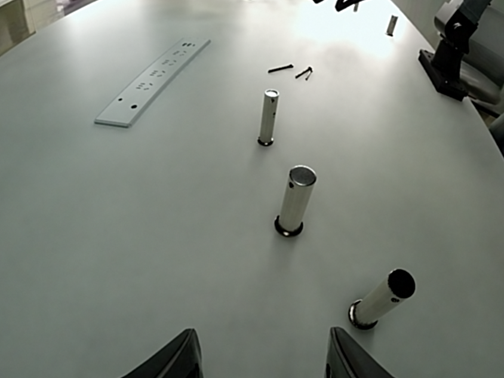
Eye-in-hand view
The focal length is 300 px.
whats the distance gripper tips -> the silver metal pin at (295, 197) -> 136mm from the fingertips.
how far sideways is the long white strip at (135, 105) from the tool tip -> It's 172mm to the left.
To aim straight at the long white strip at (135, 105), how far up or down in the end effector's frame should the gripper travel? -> It's 82mm up.
